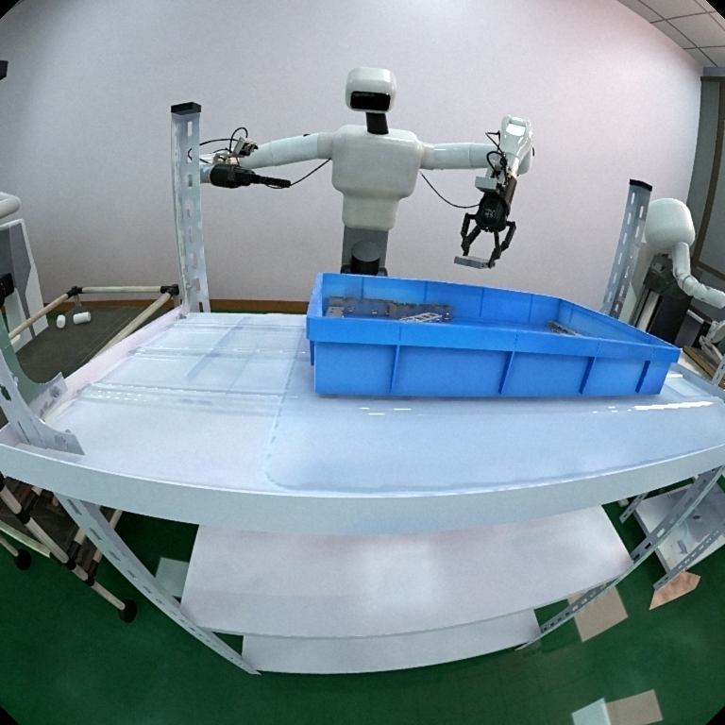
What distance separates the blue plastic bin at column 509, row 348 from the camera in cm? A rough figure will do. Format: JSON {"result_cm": 33}
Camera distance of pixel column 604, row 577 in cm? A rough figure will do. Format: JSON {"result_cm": 52}
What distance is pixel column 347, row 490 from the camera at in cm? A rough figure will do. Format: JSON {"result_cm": 22}
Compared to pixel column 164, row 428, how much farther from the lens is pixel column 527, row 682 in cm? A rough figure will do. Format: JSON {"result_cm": 49}
